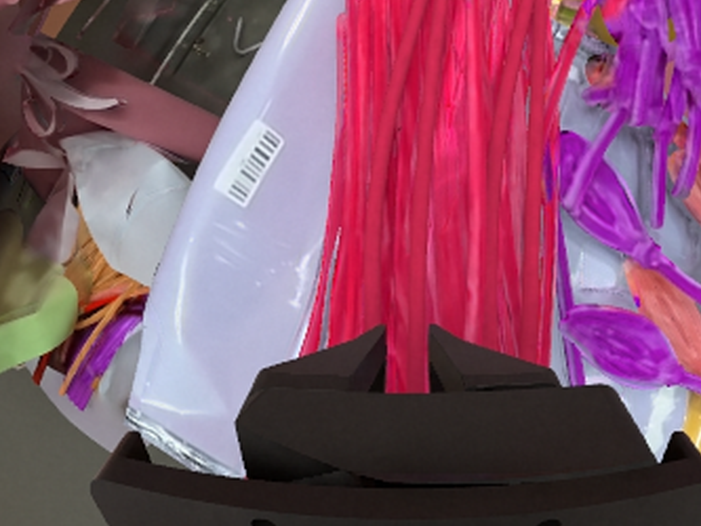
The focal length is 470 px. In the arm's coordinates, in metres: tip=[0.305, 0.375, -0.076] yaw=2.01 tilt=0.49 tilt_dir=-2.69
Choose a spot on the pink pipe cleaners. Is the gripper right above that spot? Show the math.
Pink pipe cleaners: pixel (476, 259)
Spot straight below the gripper: (407, 338)
Offset right in the picture: about 0.025 m
Offset up in the picture: about 0.029 m
Picture right, in the arm's axes = (cos(yaw), sin(yaw)) = (cos(2.01), sin(2.01)) = (-0.425, 0.905)
Picture up, in the arm's axes = (-sin(yaw), cos(yaw)) = (-0.905, -0.425)
Move = offset right * picture right + offset up * picture up = 0.025 * (-0.425, 0.905) + 0.029 * (-0.905, -0.425) = (-0.037, 0.010) m
New position = tip + move = (0.305, 0.375) + (-0.037, 0.010) = (0.268, 0.385) m
Length of the move = sqrt((-0.037)^2 + 0.010^2) = 0.038 m
Lined up (within 0.02 m)? 0.038 >= 0.02, so no
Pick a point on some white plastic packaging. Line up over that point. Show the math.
White plastic packaging: pixel (262, 215)
Spot straight below the gripper: (407, 338)
Offset right in the picture: about -0.067 m
Offset up in the picture: about 0.053 m
Picture right, in the arm's axes = (cos(yaw), sin(yaw)) = (cos(2.01), sin(2.01)) = (-0.425, 0.905)
Picture up, in the arm's axes = (-sin(yaw), cos(yaw)) = (-0.905, -0.425)
Move = offset right * picture right + offset up * picture up = -0.067 * (-0.425, 0.905) + 0.053 * (-0.905, -0.425) = (-0.019, -0.083) m
New position = tip + move = (0.305, 0.375) + (-0.019, -0.083) = (0.286, 0.292) m
Length of the move = sqrt((-0.019)^2 + (-0.083)^2) = 0.085 m
Already lined up (within 0.02 m)? 0.085 >= 0.02, so no
